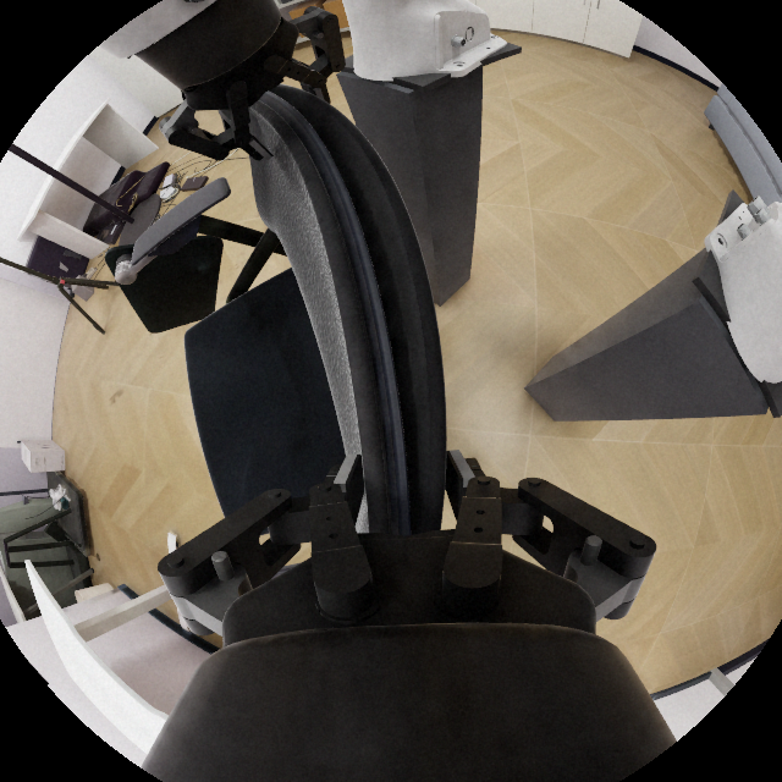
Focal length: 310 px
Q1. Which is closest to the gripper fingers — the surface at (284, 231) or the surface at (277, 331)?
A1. the surface at (284, 231)

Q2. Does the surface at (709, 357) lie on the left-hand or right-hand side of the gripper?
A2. right

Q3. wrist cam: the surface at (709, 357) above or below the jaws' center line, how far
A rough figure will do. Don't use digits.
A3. seven centimetres up

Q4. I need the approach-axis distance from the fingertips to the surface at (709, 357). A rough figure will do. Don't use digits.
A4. six centimetres

